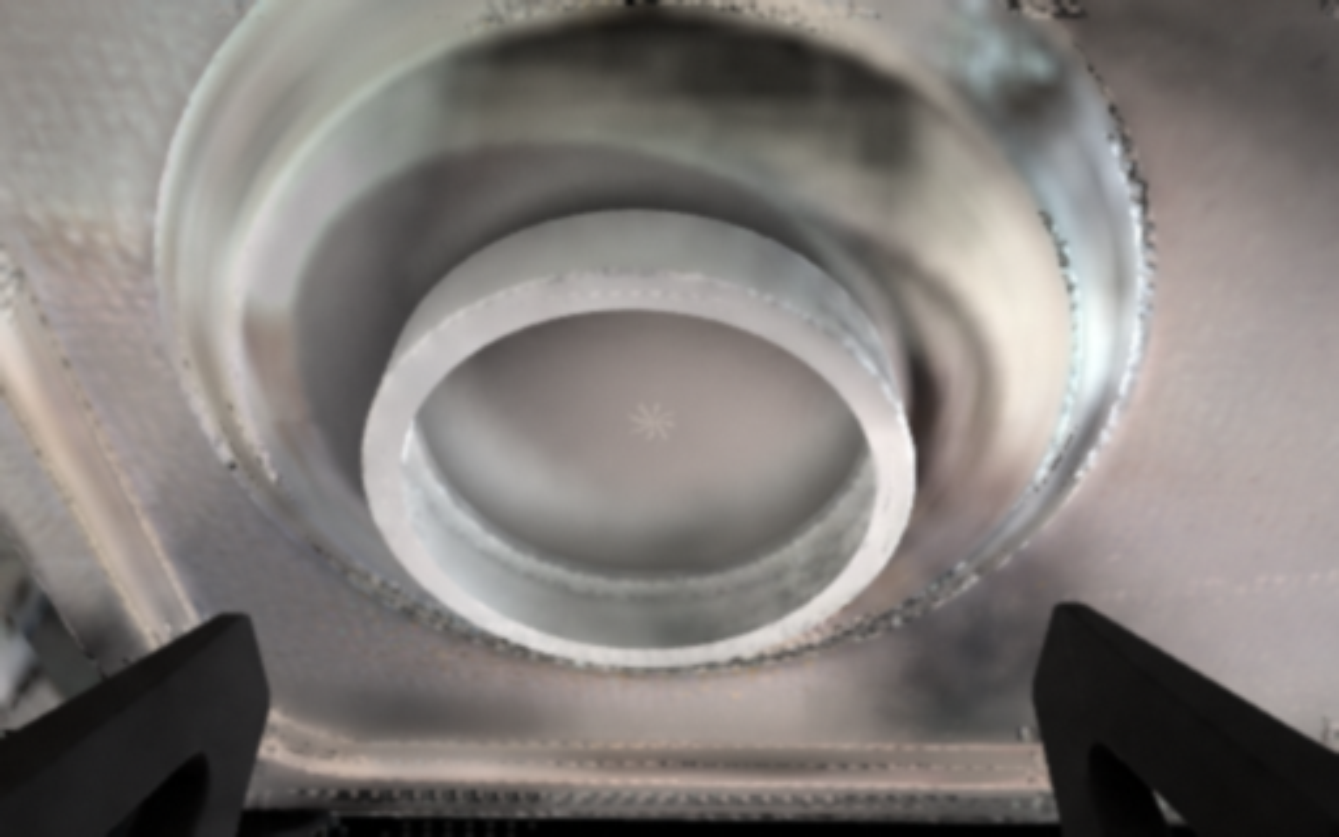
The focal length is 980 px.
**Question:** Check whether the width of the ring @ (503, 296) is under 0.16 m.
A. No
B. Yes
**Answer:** B

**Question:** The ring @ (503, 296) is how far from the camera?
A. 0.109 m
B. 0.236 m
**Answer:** A

